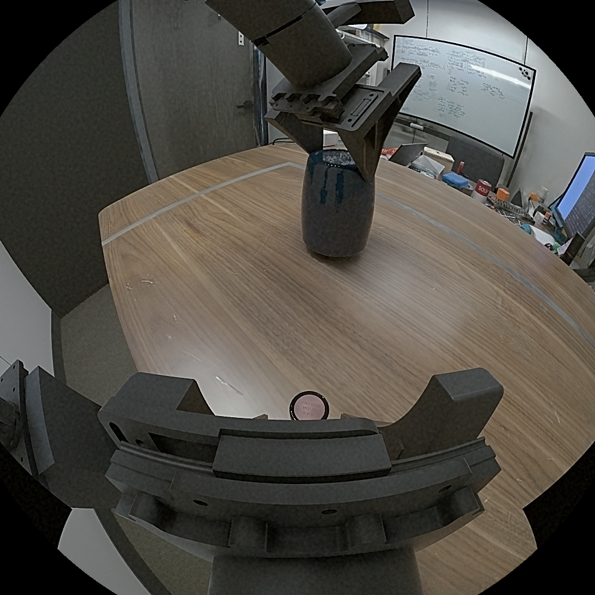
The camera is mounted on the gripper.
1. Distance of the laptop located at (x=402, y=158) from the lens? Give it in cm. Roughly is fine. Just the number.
76
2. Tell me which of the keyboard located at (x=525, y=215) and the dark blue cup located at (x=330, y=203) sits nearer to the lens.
dark blue cup
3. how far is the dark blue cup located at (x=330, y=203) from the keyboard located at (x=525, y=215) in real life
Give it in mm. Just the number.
1130
